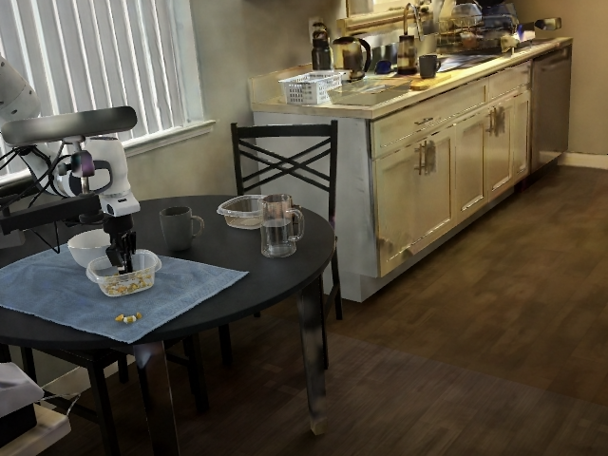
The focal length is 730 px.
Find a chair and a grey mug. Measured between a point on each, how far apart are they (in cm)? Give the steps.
Chair: at (257, 133), depth: about 304.0 cm
Grey mug: at (182, 223), depth: about 202.1 cm
Difference across the image: about 40.6 cm
Depth difference = 304.0 - 202.1 = 101.9 cm
Total distance = sqrt(difference across the image^2 + depth difference^2) = sqrt(40.6^2 + 101.9^2) = 109.7 cm
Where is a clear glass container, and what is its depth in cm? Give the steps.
Location: (273, 243)
Edges: (279, 193), (284, 256)
Span in pixels = sqrt((284 - 279)^2 + (256 - 193)^2) = 63 px
Physical span: about 17.0 cm
Depth = focal length * physical span / span in pixels = 730 * 17.0 / 63 = 197.0 cm
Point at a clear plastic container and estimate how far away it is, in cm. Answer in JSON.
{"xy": [121, 286], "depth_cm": 175.8}
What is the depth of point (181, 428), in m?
2.532
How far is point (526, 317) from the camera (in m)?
3.083
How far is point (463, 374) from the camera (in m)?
2.707
